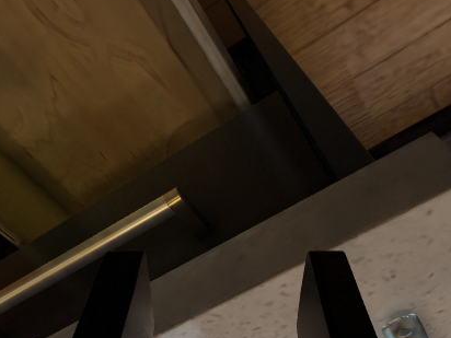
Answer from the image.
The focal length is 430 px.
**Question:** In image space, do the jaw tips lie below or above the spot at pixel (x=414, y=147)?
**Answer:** below

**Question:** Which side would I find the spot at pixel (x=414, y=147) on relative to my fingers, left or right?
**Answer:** right

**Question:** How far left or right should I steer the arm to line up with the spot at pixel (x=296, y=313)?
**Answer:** right 0.031 m

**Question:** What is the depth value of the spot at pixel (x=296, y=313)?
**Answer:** approximately 0.186 m

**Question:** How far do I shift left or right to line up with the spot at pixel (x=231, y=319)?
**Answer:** right 0.003 m

